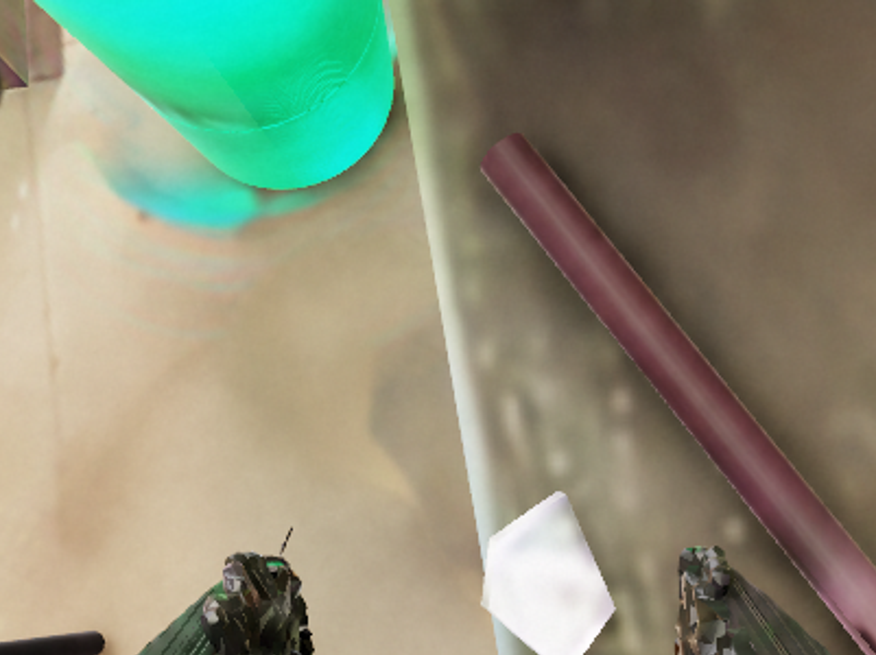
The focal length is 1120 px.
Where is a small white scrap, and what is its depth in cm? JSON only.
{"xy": [569, 592], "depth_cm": 14.7}
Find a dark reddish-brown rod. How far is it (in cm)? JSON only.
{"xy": [599, 274], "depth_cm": 14.8}
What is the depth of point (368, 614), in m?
0.911
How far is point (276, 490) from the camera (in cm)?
93.4
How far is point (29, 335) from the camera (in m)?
0.974
